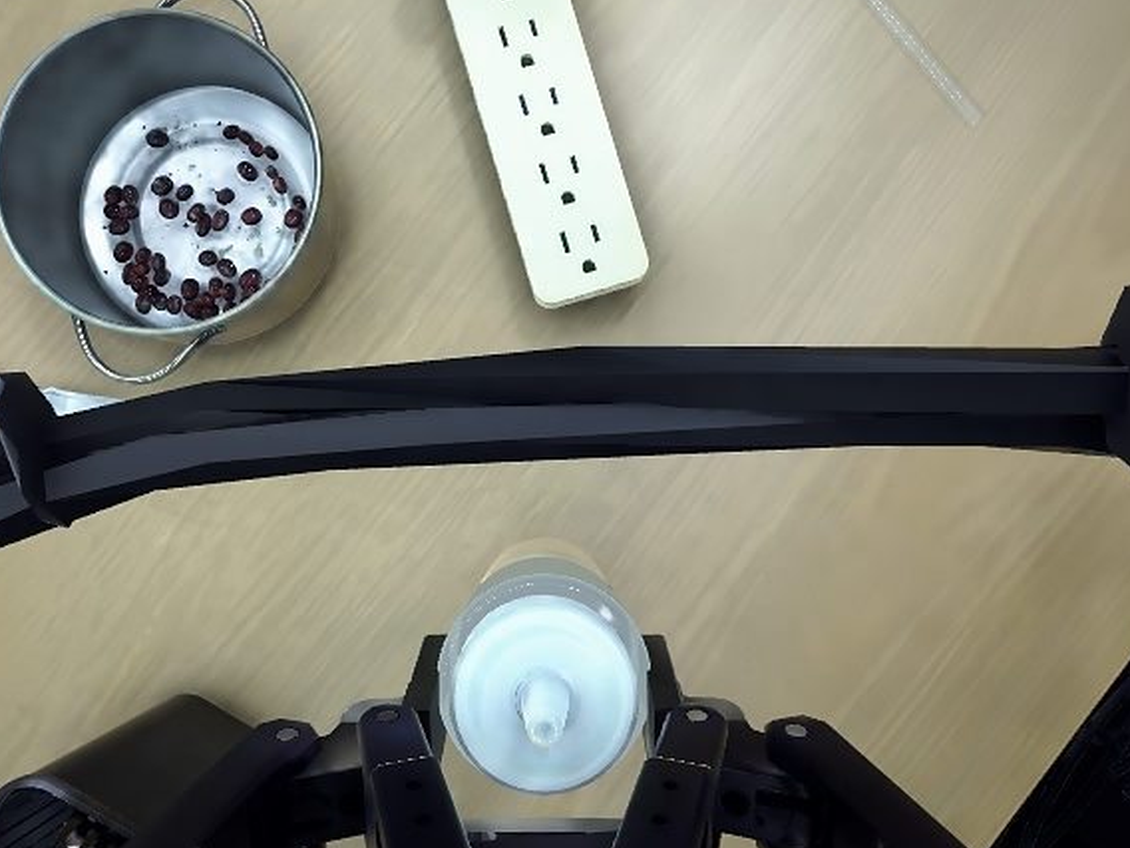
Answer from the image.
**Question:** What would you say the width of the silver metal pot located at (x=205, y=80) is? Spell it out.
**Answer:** one hundred twenty-six millimetres

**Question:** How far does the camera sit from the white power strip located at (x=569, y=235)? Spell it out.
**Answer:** three hundred forty-three millimetres

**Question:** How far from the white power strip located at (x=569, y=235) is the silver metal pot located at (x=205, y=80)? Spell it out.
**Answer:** one hundred sixty-eight millimetres

